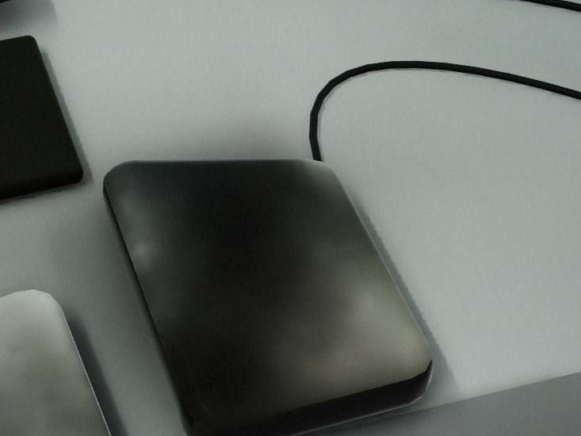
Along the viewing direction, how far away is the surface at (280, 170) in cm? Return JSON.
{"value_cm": 42.8}
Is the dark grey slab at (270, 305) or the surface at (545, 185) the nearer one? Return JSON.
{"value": "dark grey slab at (270, 305)"}
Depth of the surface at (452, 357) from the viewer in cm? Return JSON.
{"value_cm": 39.2}
